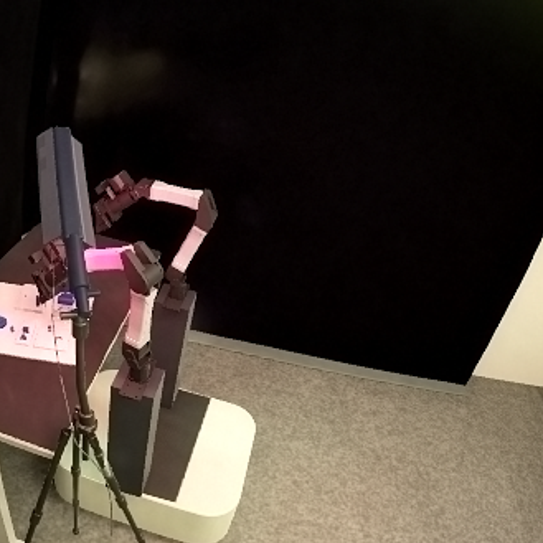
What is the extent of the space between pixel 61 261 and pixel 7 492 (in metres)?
1.187

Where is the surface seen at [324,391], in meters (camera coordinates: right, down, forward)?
(0.316, 0.721, 3.041)

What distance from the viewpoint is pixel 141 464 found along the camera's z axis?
5.550 ft

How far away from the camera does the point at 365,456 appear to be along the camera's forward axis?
2653 millimetres

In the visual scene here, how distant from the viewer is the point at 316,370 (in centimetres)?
319.9

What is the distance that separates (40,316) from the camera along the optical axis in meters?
1.686

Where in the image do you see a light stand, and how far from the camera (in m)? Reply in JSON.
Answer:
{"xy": [56, 147], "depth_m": 1.247}

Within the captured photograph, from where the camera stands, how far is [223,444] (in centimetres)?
213.6

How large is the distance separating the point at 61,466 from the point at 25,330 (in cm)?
61.2

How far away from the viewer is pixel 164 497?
5.990 ft

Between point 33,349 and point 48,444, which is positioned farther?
point 33,349

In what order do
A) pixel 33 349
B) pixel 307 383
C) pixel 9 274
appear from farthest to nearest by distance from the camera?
pixel 307 383 → pixel 9 274 → pixel 33 349

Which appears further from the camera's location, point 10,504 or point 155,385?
point 10,504

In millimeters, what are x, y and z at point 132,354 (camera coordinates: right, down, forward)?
(-410, 247, 1492)

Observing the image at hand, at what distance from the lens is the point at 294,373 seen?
3.124 m

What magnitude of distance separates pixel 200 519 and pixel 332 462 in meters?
0.947

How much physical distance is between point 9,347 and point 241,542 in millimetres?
1283

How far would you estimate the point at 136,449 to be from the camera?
5.427 feet
